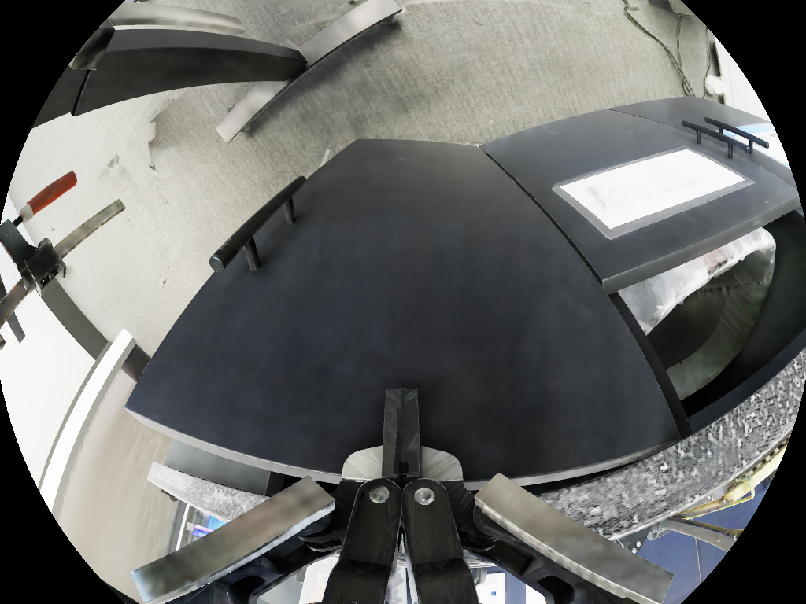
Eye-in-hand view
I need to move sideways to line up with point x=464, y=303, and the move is 37 millimetres right.
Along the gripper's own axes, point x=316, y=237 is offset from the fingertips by 72 millimetres left, 33 millimetres up and 147 millimetres forward.
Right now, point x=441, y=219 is 194 millimetres from the gripper tips.
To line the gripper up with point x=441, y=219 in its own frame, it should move 37 millimetres right and 40 millimetres up.
